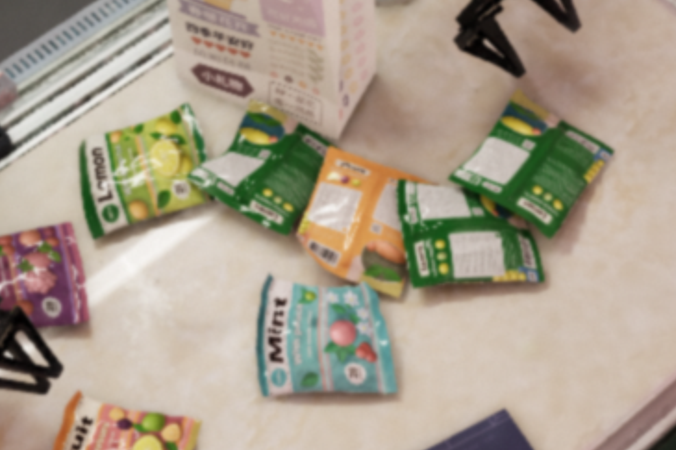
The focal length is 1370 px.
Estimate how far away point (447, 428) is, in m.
1.48
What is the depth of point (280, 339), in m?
1.49
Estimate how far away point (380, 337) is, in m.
1.50
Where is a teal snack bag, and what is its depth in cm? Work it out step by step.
Pixel: (332, 349)
Endpoints: (257, 334), (386, 332)
Apparent size = √((386 − 257)² + (334 − 332)²) = 129 px
Physical size ≈ 14.2 cm
Distance from the camera = focal length × physical size / apparent size = 1370 × 14.2 / 129 = 150.8 cm
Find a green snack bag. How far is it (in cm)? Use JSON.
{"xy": [262, 178], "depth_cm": 157.6}
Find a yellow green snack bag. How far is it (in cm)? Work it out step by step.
Pixel: (117, 189)
Endpoints: (81, 191), (205, 150)
Apparent size = √((205 − 81)² + (191 − 150)²) = 131 px
Physical size ≈ 15.4 cm
Distance from the camera = focal length × physical size / apparent size = 1370 × 15.4 / 131 = 161.1 cm
